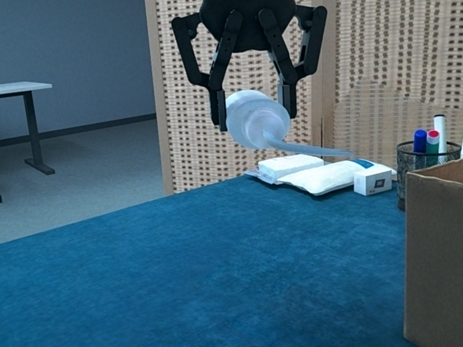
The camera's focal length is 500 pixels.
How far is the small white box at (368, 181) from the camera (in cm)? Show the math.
Actual span ≈ 6.4 cm
Edges: (354, 185), (391, 176)
Apparent span = sqrt((391 - 354)^2 + (185 - 176)^2) = 38 px
Depth = focal length * actual span / apparent span = 500 * 6.4 / 38 = 84.2 cm
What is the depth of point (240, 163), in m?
1.539
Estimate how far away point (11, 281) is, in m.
0.624
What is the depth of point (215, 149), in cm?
155.9
